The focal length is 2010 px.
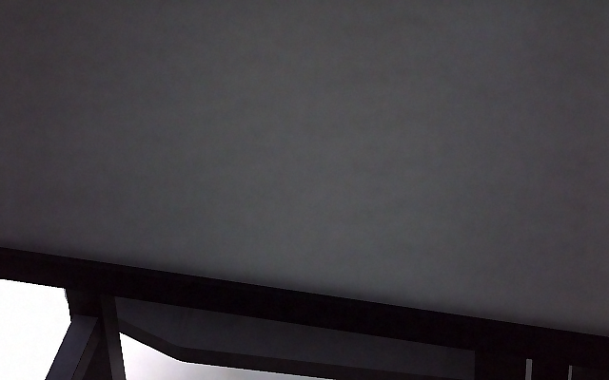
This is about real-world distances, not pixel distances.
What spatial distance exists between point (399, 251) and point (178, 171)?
92mm

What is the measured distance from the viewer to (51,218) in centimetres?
82.5

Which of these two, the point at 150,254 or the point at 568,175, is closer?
the point at 568,175

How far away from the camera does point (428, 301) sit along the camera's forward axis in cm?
80.2

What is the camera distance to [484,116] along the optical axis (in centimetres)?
73.4

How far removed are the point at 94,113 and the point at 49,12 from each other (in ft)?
0.157

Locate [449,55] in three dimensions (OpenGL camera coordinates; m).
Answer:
(0.052, 0.048, -0.720)

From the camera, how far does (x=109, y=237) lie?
824 millimetres

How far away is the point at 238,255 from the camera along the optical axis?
0.812 m

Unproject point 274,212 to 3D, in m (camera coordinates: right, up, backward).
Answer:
(-0.012, -0.009, -0.791)

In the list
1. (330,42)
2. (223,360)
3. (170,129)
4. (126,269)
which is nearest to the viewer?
(330,42)

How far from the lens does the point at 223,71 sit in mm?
751

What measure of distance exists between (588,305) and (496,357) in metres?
0.301

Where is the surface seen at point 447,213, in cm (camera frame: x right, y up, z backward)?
(5.5, -0.9, -76.9)

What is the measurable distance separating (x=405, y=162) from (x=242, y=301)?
10.7 centimetres

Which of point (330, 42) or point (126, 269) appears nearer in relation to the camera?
point (330, 42)

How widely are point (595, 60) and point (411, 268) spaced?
5.14 inches

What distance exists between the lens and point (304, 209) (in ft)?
2.580

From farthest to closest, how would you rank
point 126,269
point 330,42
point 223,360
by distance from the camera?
point 223,360 > point 126,269 > point 330,42

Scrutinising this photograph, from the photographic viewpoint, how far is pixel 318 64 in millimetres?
738

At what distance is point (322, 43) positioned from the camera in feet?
2.398

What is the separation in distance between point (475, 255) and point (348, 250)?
5.1 centimetres

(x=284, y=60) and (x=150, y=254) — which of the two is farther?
(x=150, y=254)
